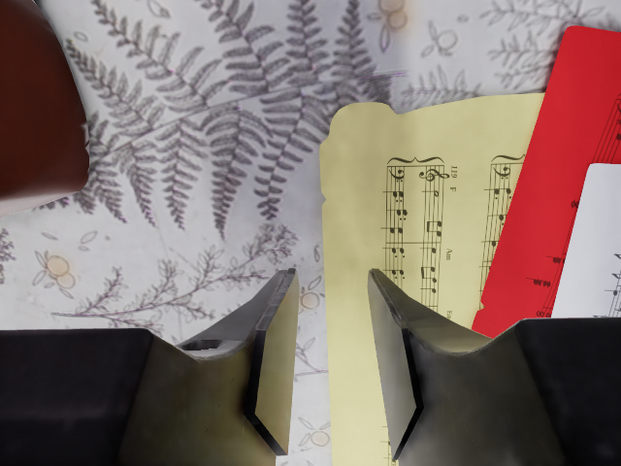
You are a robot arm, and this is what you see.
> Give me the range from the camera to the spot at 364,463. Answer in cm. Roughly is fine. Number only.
20
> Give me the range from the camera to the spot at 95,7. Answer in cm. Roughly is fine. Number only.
15
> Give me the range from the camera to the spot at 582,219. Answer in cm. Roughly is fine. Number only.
15
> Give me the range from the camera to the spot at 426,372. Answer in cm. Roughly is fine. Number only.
7
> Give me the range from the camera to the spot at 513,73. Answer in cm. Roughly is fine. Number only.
14
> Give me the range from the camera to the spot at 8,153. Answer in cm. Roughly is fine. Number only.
12
